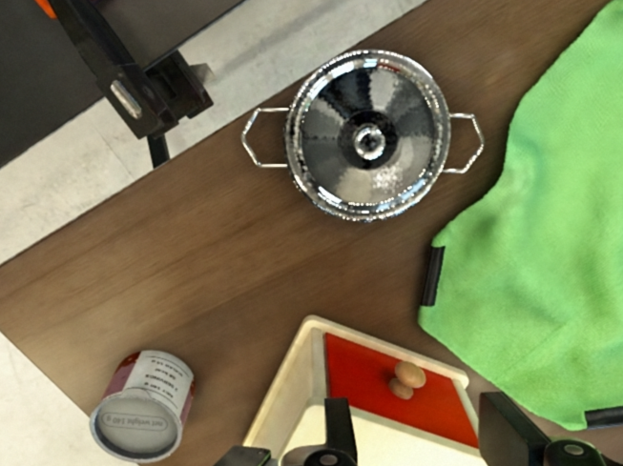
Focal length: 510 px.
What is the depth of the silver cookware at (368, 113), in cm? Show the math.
Physical span: about 9.8 cm
Endpoints: (368, 49), (368, 218)
Span in pixels = 218 - 49 = 169 px
Depth = focal length * physical span / span in pixels = 510 * 9.8 / 169 = 29.6 cm
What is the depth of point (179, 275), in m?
0.375
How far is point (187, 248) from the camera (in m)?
0.365
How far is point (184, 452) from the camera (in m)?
0.456
